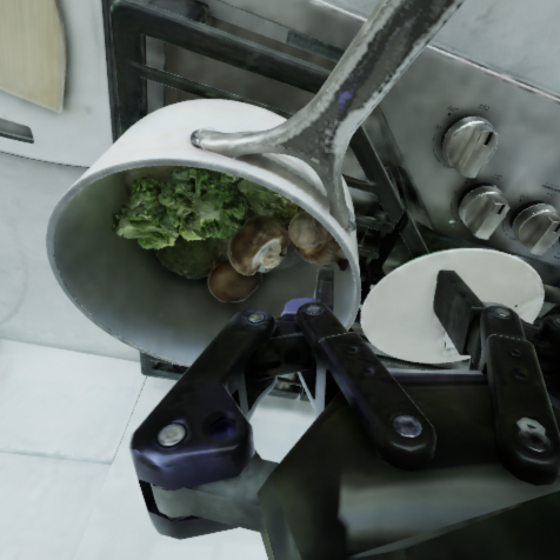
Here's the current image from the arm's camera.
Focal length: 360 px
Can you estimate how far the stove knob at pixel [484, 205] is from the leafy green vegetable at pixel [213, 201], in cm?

23.6 cm

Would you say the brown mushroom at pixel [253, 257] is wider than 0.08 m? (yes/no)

no

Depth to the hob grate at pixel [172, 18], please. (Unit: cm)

23.0 cm

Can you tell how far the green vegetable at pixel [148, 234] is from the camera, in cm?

28.2 cm

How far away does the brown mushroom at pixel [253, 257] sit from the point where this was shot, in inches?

11.6 in

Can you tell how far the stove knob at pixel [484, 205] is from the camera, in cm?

33.1 cm

